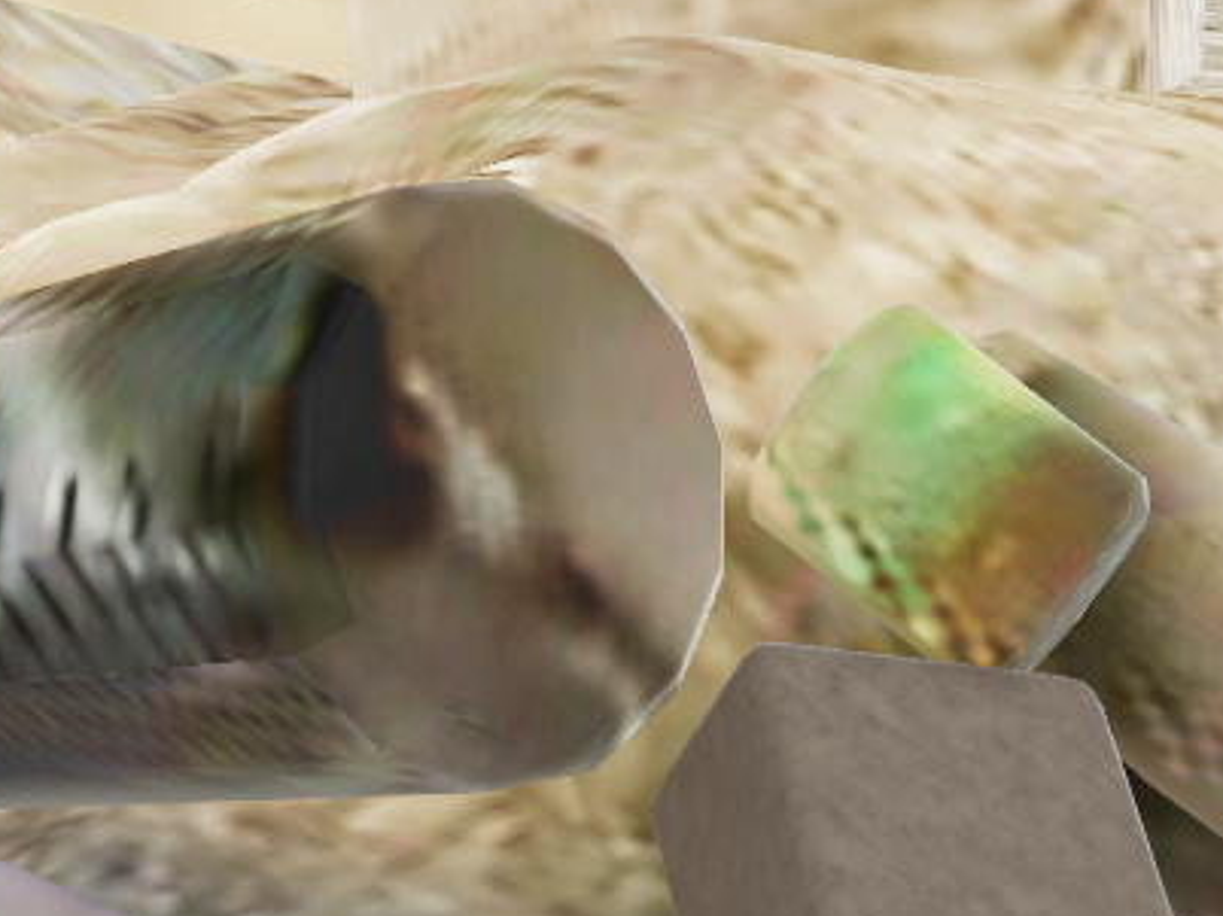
Distance of the small green-brown block at column 883, row 488 from the lens? I need it in centimeters.
Answer: 45.2 cm
In the real world, how wide is the small green-brown block at column 883, row 488? I need it in centimeters.
Answer: 3.8 cm
